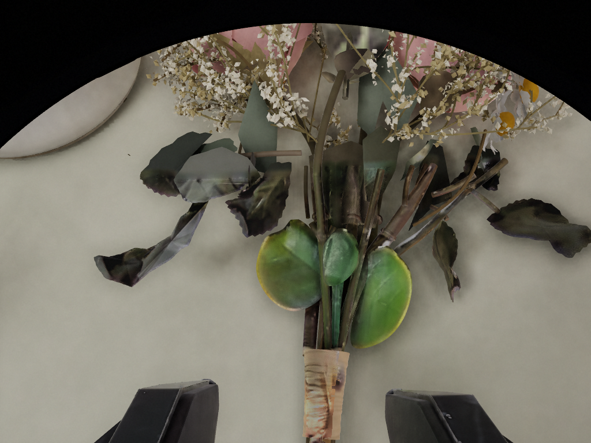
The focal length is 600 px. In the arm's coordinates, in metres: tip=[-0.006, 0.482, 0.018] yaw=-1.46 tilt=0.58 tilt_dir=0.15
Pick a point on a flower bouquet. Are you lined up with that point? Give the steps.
Flower bouquet: at (357, 260)
Going straight down, the gripper lands at: (302, 429)
Error right in the image ≈ 0.014 m
Error up in the image ≈ 0.040 m
Image right, in the arm's axes = (cos(yaw), sin(yaw)) = (cos(-1.46), sin(-1.46)) = (0.111, -0.994)
Image up, in the arm's axes = (-sin(yaw), cos(yaw)) = (0.994, 0.111)
Move = error right × image right + error up × image up = 0.014 × (0.111, -0.994) + 0.040 × (0.994, 0.111) = (0.041, -0.009) m
Target = tip + move = (-0.006, 0.482) + (0.041, -0.009) = (0.035, 0.473) m
Distance to move = √(0.041² + (-0.009)²) = 0.042 m
Lined up (within 0.02 m)? 0.042 ≥ 0.02, so no
